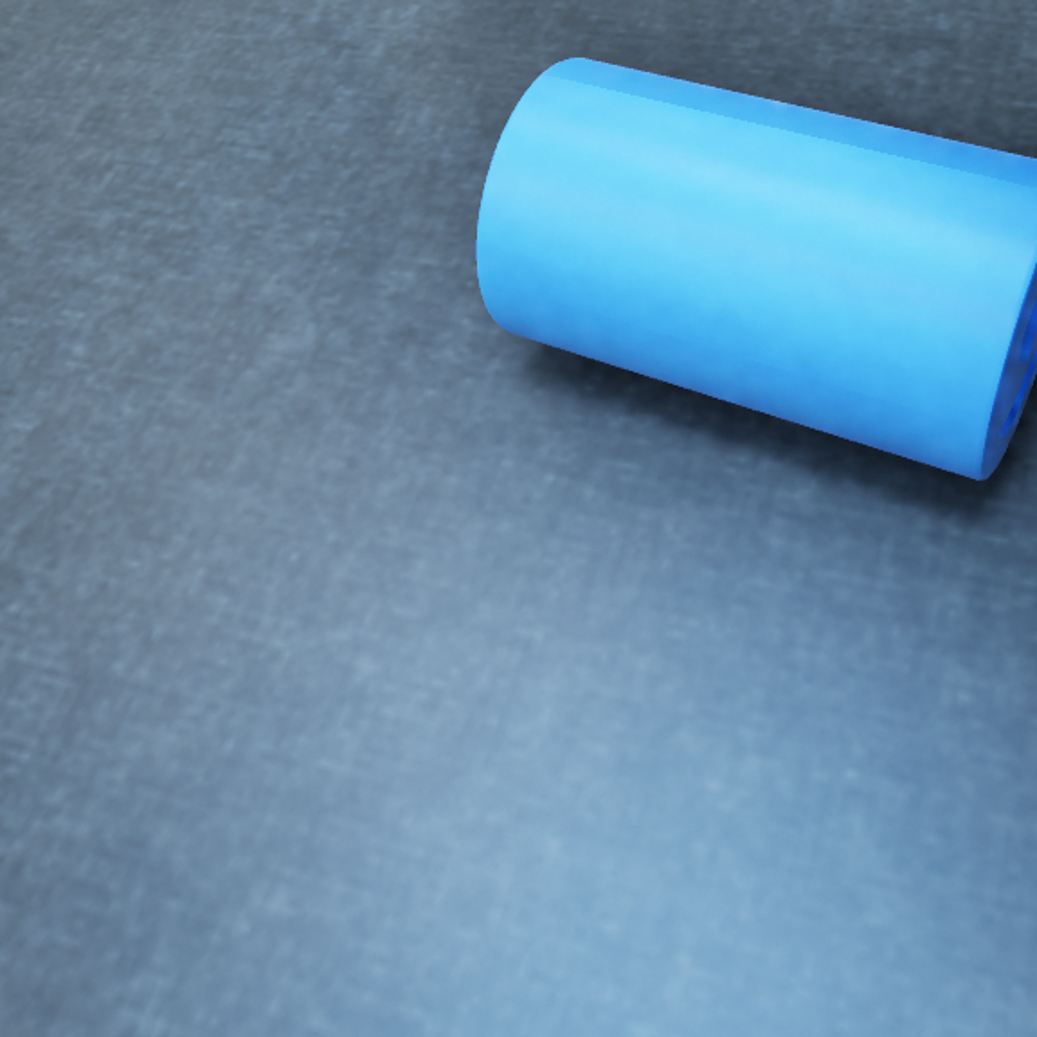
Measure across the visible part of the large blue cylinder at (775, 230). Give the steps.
Real size ≈ 3.2 cm
Edge pixels: (723, 399), (813, 110)
Apparent size = sqrt((813 - 723)^2 + (399 - 110)^2) = 303 px
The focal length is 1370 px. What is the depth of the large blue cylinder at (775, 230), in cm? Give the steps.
Depth = focal length * real size / apparent size = 1370 * 3.2 / 303 = 14.5 cm
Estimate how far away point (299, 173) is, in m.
0.197
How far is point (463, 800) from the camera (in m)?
0.139
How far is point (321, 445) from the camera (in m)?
0.168
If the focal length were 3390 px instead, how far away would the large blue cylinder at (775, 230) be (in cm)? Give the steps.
Depth = focal length * real size / apparent size = 3390 * 3.2 / 303 = 35.8 cm
